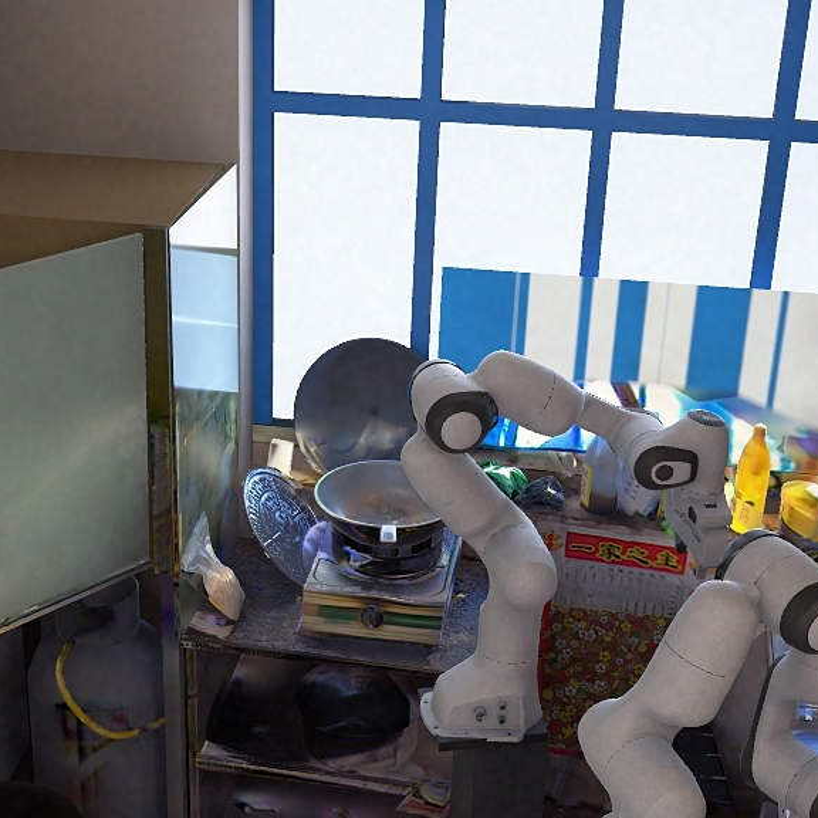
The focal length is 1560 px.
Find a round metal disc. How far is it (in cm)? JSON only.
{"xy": [288, 534], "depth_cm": 337.3}
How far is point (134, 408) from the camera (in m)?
2.921
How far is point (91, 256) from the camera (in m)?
2.740
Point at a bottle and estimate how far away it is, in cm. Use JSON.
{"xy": [600, 482], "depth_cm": 335.9}
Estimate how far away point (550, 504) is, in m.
3.406
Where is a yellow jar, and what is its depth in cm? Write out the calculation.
Location: (807, 517)
Endpoints: (797, 538), (805, 481)
Size in the image = √((805 − 797)² + (538 − 481)²) = 58 px
Real size ≈ 12.3 cm
Depth = focal length × real size / size in the image = 1560 × 12.3 / 58 = 330.8 cm
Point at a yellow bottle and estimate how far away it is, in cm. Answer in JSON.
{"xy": [753, 459], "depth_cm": 326.4}
